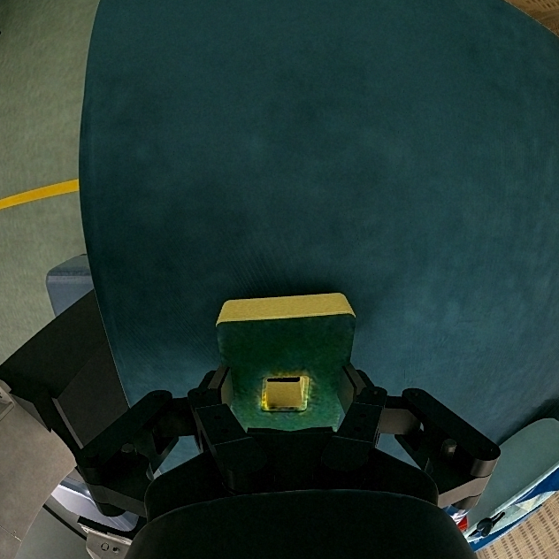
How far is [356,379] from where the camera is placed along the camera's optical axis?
0.432ft

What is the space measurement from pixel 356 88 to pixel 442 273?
132 millimetres

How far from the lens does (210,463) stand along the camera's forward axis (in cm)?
7.1

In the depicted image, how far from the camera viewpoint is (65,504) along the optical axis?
0.352 meters

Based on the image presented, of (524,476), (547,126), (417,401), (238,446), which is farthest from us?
(524,476)

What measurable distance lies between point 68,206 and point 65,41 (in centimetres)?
73.9

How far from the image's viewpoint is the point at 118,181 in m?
0.150

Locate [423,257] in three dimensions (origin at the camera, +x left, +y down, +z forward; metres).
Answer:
(-0.094, -0.014, 0.168)

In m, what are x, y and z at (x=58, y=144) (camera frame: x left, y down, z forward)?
(0.874, -0.534, 0.788)

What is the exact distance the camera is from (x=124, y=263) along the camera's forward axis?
0.169 metres

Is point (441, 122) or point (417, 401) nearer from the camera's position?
point (417, 401)

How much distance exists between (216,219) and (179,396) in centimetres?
14.9

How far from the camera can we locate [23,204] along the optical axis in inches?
34.02

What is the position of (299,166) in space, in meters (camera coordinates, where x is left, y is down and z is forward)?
(-0.011, -0.063, 0.149)

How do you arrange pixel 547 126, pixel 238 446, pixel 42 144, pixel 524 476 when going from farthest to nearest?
pixel 42 144, pixel 524 476, pixel 547 126, pixel 238 446

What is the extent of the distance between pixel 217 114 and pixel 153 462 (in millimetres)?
173

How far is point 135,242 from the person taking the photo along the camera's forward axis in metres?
0.164

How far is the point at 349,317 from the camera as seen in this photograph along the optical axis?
0.459 feet

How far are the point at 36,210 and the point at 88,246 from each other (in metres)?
1.194

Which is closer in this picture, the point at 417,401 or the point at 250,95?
the point at 417,401

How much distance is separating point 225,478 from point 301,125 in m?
0.162

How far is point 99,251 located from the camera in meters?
0.166
